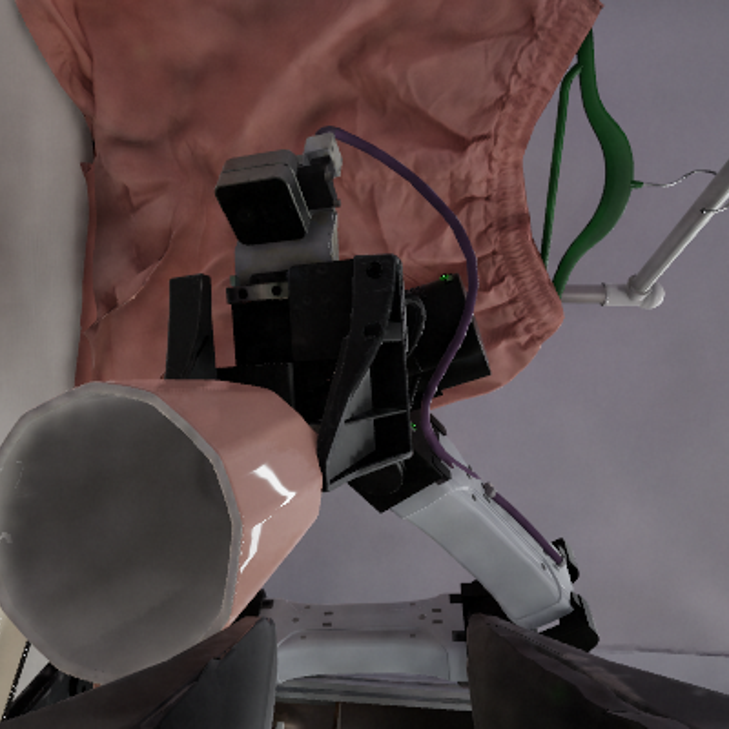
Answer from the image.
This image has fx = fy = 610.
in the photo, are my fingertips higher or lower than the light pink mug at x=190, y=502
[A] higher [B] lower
[B]

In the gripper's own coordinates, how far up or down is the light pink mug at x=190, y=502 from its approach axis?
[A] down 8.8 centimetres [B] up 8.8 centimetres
[A]

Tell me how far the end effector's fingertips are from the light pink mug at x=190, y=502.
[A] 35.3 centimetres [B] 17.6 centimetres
[B]

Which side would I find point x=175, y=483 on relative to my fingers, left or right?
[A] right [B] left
[B]

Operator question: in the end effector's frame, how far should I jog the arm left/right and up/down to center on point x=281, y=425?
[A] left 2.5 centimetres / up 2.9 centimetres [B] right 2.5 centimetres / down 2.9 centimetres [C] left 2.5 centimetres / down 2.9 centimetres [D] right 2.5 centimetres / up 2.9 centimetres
[C]

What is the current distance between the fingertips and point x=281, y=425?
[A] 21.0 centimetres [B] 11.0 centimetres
[B]

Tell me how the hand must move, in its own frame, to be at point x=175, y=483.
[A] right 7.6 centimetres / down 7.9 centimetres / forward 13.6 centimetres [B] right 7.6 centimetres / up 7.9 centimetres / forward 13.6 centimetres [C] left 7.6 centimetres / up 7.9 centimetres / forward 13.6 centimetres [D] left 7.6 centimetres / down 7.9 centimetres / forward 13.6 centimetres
[D]

